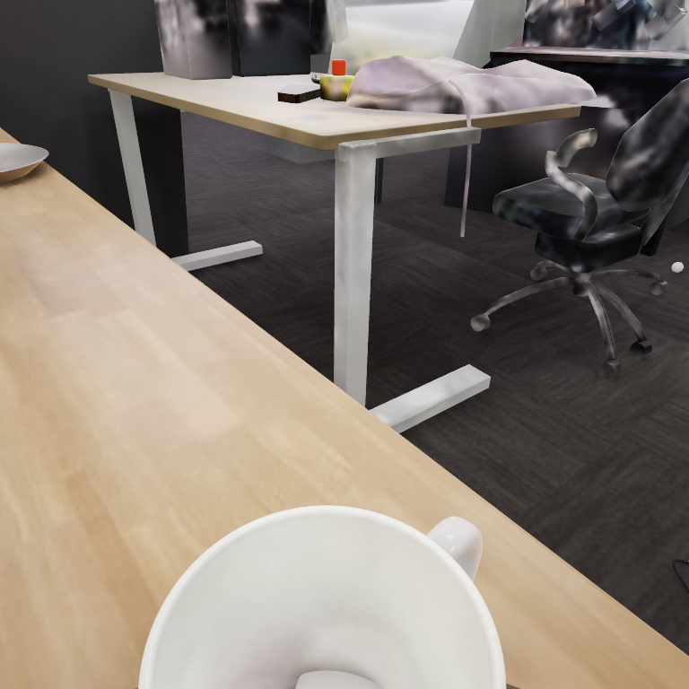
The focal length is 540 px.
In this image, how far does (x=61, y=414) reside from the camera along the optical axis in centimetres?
30.2

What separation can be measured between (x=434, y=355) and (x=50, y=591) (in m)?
1.562

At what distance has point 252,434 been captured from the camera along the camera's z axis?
0.290 m

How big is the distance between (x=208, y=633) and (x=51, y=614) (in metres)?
0.104

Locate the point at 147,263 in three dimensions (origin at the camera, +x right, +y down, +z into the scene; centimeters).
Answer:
(-18.1, -7.5, 49.4)

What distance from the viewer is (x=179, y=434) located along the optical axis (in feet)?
0.949

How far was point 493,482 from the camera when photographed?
124.2cm

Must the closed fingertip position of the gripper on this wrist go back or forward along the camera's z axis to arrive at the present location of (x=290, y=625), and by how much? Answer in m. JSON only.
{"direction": "forward", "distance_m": 0.019}

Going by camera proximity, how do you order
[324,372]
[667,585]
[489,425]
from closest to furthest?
[667,585] < [489,425] < [324,372]

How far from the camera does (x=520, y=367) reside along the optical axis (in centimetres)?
166.6

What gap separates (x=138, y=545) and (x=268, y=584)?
0.351ft

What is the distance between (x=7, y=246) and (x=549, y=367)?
1.505 meters

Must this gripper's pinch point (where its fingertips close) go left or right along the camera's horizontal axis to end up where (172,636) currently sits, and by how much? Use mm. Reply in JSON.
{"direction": "left", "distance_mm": 33}

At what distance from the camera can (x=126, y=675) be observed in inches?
7.17

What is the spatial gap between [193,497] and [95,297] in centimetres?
24.7

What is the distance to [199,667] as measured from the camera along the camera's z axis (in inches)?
5.22

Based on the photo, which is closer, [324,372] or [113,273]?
[113,273]

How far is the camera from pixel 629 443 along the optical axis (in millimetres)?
1366

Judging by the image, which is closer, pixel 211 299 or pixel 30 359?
pixel 30 359

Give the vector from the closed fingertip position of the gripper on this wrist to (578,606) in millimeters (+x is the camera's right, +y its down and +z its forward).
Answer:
(94, 11, 67)

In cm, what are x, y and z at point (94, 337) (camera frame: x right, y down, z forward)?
(-17.5, -0.5, 37.6)

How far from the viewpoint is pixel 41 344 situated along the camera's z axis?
0.367 meters

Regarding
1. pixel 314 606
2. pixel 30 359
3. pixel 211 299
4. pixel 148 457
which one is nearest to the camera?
pixel 314 606

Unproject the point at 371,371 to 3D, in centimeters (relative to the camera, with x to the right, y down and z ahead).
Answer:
(8.3, 8.3, 163.0)

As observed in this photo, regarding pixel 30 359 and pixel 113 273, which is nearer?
pixel 30 359

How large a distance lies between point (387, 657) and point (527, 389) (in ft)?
4.908

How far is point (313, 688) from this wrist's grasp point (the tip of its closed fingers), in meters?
0.033
